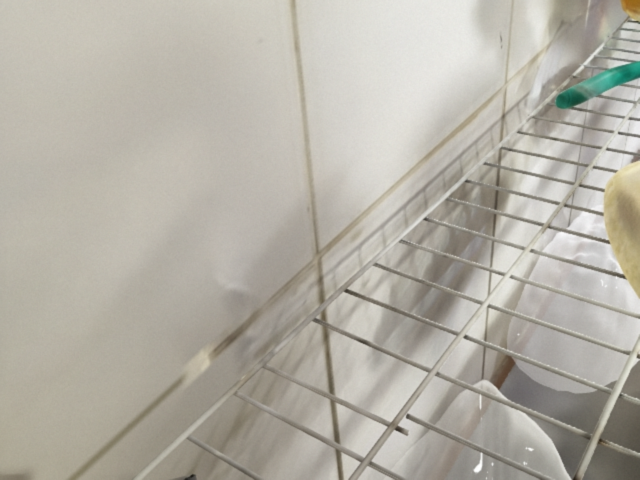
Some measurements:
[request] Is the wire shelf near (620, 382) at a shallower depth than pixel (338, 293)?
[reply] yes
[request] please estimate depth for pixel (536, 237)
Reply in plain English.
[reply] Pixel (536, 237) sits about 459 mm away.
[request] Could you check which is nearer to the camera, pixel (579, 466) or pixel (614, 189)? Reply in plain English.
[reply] Pixel (579, 466) is the nearer one.
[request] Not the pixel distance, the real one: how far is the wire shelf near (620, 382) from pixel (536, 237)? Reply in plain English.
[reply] 137 mm or so.
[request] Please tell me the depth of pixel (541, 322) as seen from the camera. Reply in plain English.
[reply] The depth is 392 mm.
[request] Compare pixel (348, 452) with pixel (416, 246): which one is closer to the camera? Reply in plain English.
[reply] Going with pixel (348, 452).
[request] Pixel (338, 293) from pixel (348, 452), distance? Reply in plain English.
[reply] It comes to 119 mm.
